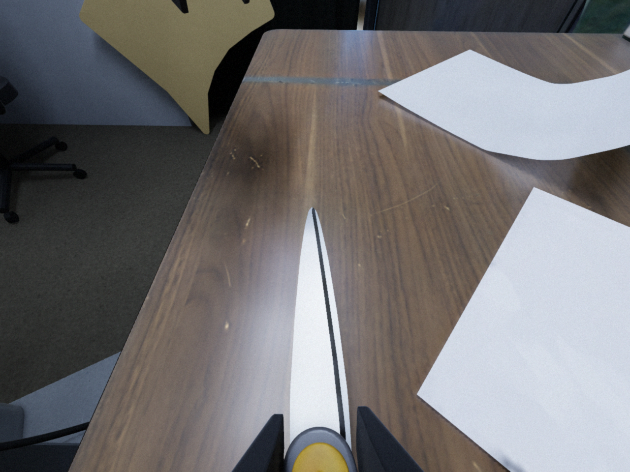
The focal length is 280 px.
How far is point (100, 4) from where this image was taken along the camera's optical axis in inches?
51.41

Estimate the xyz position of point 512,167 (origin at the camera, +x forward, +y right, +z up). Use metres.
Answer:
(0.289, 0.204, 0.071)

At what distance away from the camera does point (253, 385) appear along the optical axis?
167 millimetres

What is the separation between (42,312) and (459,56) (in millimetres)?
1576

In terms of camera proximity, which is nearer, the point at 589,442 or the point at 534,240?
the point at 589,442

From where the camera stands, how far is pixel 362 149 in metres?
0.31

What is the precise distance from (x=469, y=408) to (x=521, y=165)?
0.25 metres

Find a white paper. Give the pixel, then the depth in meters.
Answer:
(527, 101), 0.365 meters

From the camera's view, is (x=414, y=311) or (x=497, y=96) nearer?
(x=414, y=311)

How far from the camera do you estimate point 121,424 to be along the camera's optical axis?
0.16m

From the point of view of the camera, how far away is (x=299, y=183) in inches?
10.82

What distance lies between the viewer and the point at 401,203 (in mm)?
258

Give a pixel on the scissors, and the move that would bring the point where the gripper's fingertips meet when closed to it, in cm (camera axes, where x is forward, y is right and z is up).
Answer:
[317,445], offset (-0.7, -0.1, 0.1)

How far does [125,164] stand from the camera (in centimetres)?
165.4

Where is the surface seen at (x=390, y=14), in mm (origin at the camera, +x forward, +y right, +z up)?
(1467, 395, 1164)

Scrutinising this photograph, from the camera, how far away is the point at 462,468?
0.14 m

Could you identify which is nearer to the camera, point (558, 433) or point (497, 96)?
point (558, 433)

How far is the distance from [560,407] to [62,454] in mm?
825

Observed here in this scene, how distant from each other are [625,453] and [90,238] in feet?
5.59
